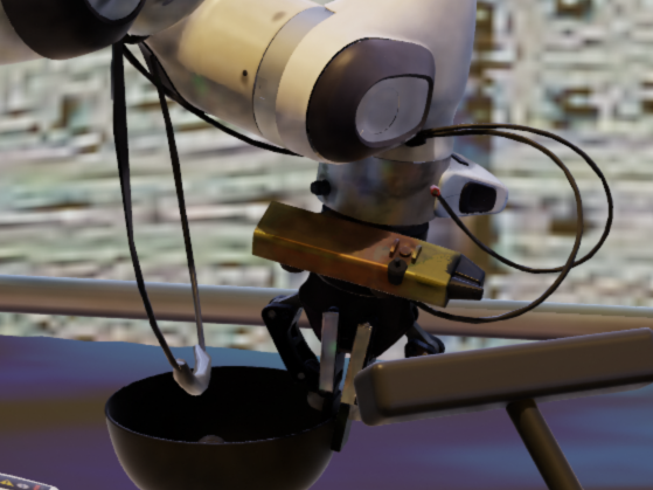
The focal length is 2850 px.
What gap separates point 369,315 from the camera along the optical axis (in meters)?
1.969

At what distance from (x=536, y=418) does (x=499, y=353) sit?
0.040 metres

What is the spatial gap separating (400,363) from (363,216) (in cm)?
43.3

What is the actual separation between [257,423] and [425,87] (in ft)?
1.205

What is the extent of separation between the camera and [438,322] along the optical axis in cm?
268.9

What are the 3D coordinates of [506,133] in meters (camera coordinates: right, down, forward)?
(0.118, -0.073, 1.872)

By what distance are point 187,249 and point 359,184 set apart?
0.187 meters

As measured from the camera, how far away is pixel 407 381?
4.879 ft

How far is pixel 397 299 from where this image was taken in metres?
1.962

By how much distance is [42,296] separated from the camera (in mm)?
2752

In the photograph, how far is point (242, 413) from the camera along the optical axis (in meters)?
2.116

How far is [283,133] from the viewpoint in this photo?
183.0 cm

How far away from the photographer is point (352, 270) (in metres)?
1.868

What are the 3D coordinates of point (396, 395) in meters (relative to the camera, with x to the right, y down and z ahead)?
(0.036, 0.078, 1.482)

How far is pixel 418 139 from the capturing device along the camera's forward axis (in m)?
1.882

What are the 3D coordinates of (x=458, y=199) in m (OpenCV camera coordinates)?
(0.090, -0.031, 1.946)
